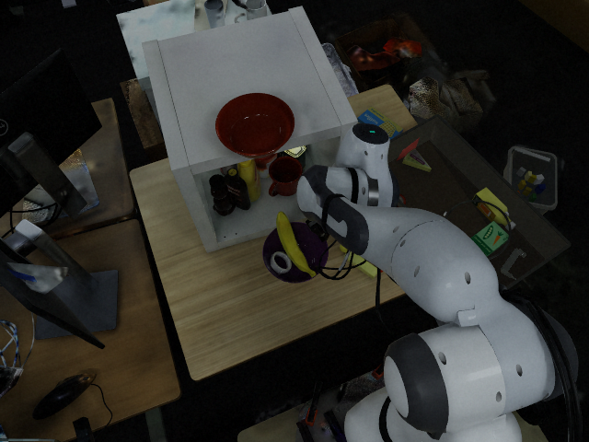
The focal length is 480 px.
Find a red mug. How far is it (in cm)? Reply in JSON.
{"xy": [282, 184], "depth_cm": 132.0}
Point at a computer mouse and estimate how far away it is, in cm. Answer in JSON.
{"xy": [45, 407], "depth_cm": 126.5}
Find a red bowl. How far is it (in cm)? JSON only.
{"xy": [259, 135], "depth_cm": 102.3}
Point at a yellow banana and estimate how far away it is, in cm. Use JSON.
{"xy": [295, 257], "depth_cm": 116.0}
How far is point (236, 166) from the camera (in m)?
1.408
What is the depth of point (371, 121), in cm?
154.1
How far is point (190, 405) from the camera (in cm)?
197.4
